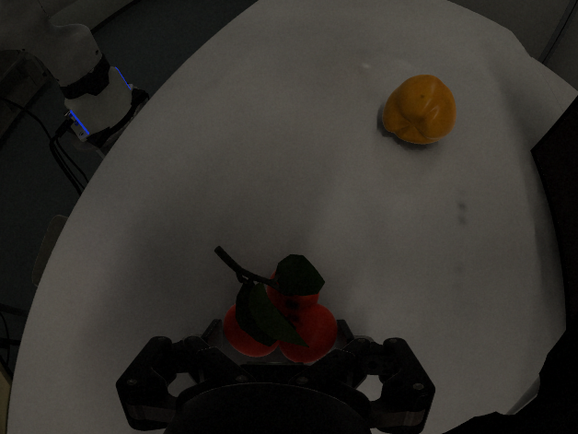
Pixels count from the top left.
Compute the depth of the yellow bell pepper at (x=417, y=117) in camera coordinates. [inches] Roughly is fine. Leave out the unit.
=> 9
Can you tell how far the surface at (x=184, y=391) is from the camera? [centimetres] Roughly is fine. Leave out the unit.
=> 9
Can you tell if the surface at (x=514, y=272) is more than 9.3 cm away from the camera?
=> yes
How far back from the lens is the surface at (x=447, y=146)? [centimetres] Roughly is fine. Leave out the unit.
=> 28
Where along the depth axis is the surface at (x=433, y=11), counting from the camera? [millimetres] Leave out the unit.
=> 504
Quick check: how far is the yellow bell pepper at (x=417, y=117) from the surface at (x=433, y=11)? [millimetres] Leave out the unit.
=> 613
